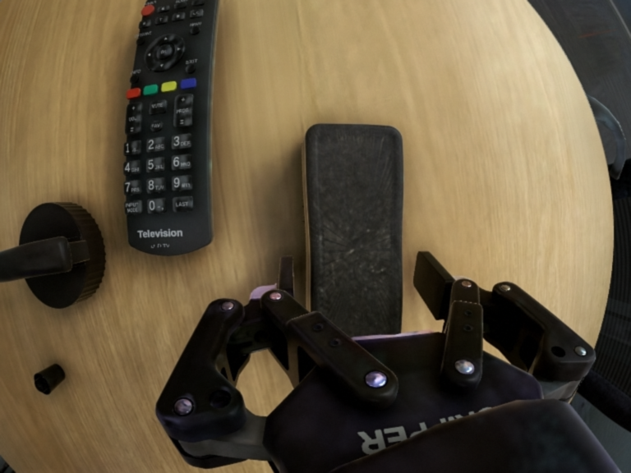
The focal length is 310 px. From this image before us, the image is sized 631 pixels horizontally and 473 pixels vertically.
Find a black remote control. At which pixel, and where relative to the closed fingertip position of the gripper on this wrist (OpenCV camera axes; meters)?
(171, 126), offset (-0.096, -0.072, -0.032)

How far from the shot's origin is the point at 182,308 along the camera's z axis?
17.2 centimetres

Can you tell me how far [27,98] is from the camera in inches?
5.91

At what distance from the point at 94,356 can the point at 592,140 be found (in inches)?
17.29

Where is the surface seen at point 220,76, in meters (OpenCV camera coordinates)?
(-0.057, -0.096, 0.164)

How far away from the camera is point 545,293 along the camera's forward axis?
19.2 centimetres

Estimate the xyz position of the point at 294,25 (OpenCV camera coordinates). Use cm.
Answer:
(-1.3, -13.3, 16.4)

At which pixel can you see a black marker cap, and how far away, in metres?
[52,380], 0.151 metres

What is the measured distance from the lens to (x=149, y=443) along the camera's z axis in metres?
0.178

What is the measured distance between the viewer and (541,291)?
191 mm

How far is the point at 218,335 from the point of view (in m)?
0.094

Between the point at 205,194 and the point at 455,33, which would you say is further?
the point at 455,33

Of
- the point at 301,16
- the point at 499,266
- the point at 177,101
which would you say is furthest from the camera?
the point at 499,266

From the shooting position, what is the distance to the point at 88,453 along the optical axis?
0.573ft

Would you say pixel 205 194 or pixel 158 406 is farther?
pixel 205 194

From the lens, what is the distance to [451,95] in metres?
0.175

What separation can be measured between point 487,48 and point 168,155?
0.227m

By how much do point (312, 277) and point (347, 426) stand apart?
0.287ft

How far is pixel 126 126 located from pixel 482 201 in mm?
218
